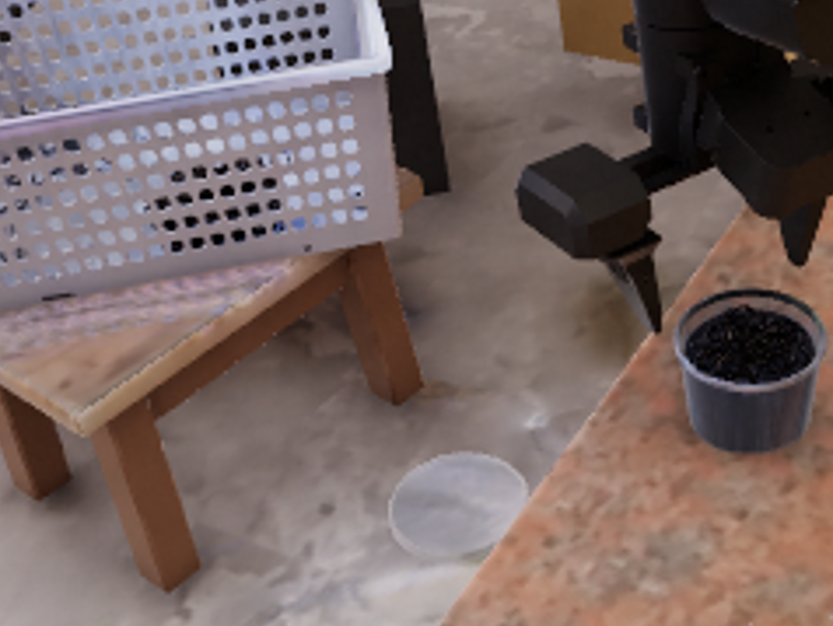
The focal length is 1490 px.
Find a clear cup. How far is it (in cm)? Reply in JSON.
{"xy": [733, 428], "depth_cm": 76.6}
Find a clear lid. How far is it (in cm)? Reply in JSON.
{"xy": [460, 498], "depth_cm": 86.7}
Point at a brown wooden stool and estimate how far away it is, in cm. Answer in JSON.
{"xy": [89, 365], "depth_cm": 73.3}
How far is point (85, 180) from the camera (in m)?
0.728
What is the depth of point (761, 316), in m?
0.787
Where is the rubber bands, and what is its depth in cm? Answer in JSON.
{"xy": [719, 340], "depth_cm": 77.3}
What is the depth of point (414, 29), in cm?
100.8
